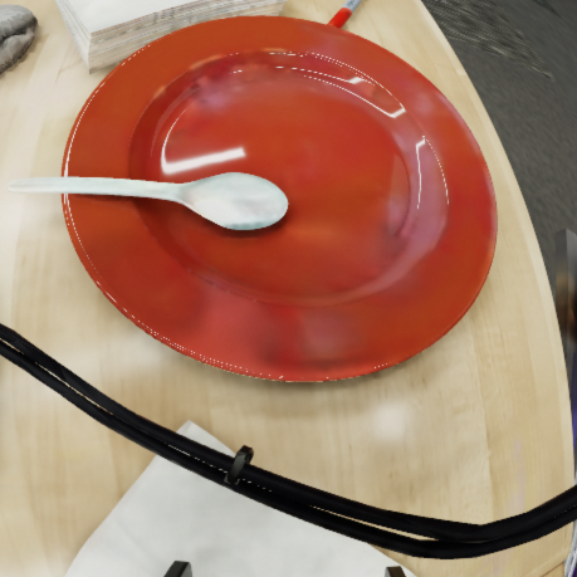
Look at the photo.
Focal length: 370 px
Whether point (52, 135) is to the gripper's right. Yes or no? No
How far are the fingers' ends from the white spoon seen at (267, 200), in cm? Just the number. 18.7
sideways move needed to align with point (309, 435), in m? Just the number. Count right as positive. 0.010
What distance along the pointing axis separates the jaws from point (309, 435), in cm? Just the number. 2.6
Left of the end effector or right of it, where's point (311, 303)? right
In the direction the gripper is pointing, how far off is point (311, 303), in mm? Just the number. 22
